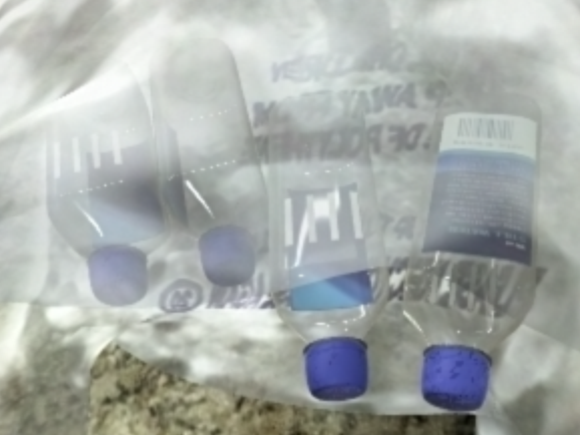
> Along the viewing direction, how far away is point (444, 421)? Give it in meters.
~0.214 m
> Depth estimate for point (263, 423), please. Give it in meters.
~0.227 m
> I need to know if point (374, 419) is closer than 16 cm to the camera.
no
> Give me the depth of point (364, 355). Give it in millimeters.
~203 mm
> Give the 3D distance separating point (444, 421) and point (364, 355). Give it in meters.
~0.062 m
